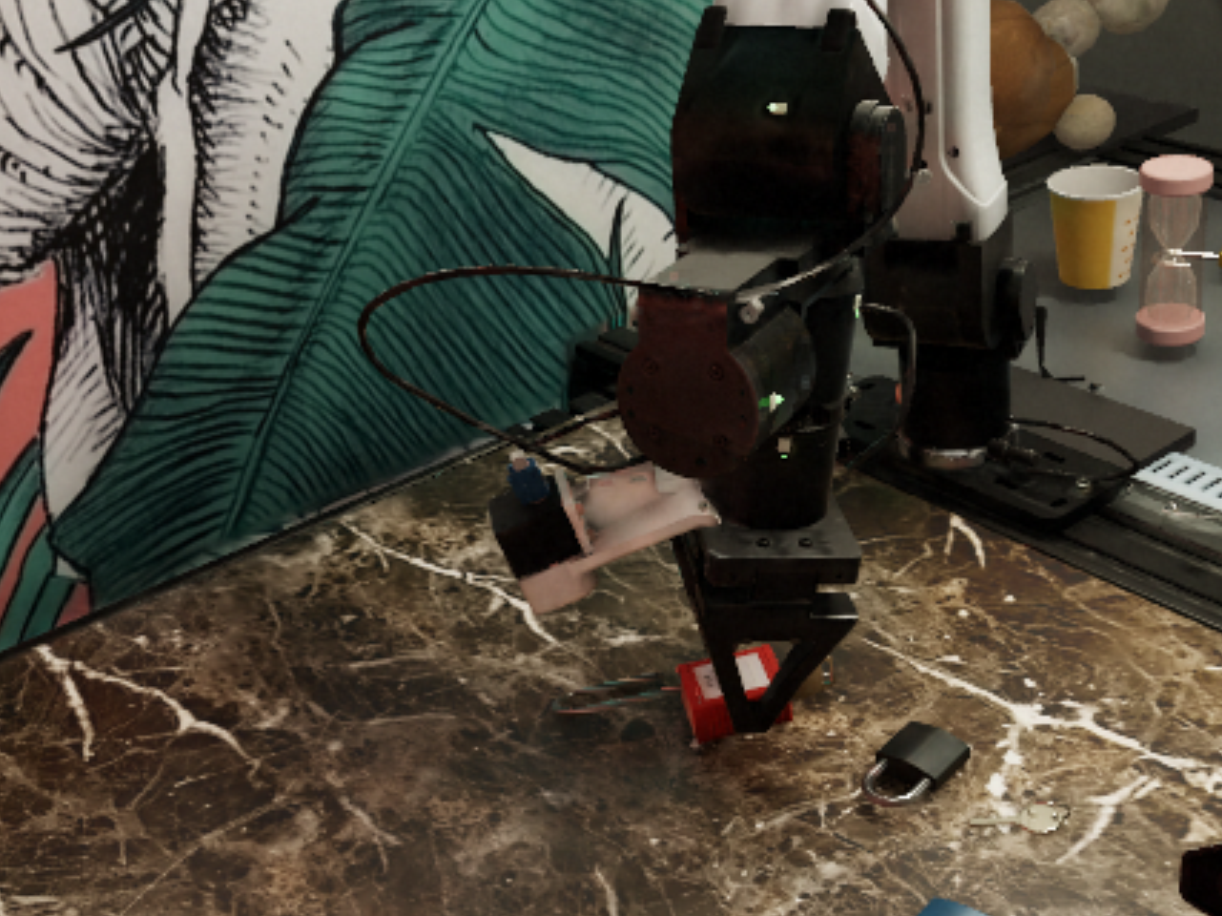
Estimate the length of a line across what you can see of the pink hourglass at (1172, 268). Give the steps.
Actual span ≈ 11.8 cm
Opposite edges: (1170, 346), (1177, 155)
Apparent span = √((1177 - 1170)² + (346 - 155)²) = 191 px
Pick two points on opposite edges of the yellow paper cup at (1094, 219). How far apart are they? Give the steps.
Actual span ≈ 8.9 cm
Opposite edges: (1094, 166), (1094, 288)
Apparent span = 288 - 166 = 122 px
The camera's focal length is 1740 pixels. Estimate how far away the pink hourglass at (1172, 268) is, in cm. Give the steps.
Distance = focal length × actual span / apparent span = 1740 × 11.8 / 191 = 107.5 cm
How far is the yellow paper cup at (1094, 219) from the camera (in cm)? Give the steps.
Distance = focal length × actual span / apparent span = 1740 × 8.9 / 122 = 126.9 cm
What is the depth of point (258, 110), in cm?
97.4
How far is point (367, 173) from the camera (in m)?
1.034
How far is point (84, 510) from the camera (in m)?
0.985
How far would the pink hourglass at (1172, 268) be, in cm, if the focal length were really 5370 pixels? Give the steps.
Distance = focal length × actual span / apparent span = 5370 × 11.8 / 191 = 331.8 cm
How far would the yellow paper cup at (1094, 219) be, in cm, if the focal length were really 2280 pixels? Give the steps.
Distance = focal length × actual span / apparent span = 2280 × 8.9 / 122 = 166.3 cm
